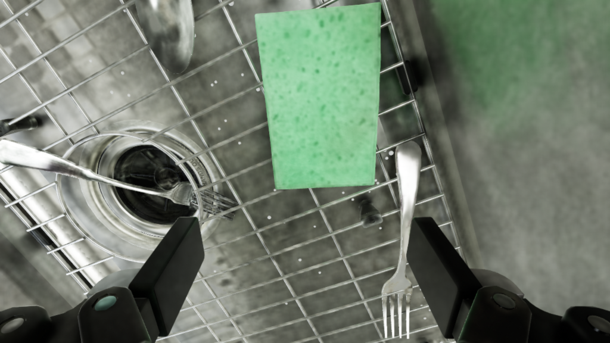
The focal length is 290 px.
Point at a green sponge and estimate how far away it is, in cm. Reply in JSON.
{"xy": [313, 99], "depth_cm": 19.2}
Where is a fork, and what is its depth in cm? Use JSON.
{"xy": [22, 151], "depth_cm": 22.6}
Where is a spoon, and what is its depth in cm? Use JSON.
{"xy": [156, 21], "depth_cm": 19.0}
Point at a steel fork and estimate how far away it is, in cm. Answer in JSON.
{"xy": [405, 181], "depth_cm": 22.2}
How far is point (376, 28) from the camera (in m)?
0.175
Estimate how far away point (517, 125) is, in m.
0.128
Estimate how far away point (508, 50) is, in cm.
11.5
